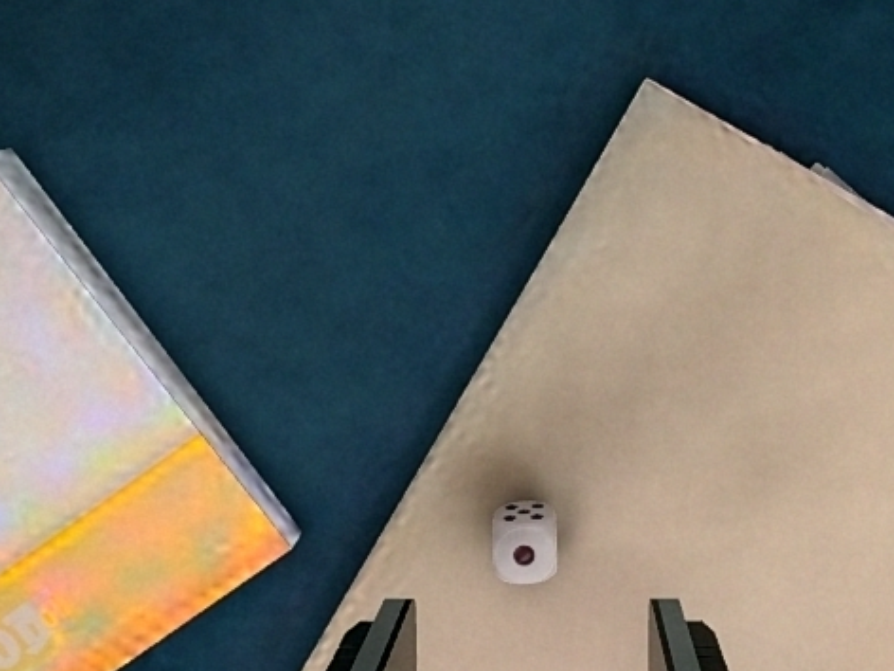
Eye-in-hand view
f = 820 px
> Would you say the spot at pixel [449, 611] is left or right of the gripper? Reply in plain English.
For alignment with the spot at pixel [449, 611], the direction of travel is left.
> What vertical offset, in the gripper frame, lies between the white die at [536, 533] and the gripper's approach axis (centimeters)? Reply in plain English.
In the wrist view, the vertical jog that puts the tool tip in line with the white die at [536, 533] is 1.0 cm up.
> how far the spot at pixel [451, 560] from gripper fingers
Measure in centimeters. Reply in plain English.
The separation between the fingertips and the spot at pixel [451, 560] measures 6.3 cm.
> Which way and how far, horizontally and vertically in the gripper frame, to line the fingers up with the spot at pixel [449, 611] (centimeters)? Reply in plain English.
The alignment correction needed for the spot at pixel [449, 611] in the gripper's own frame is 2.8 cm left and 2.3 cm down.
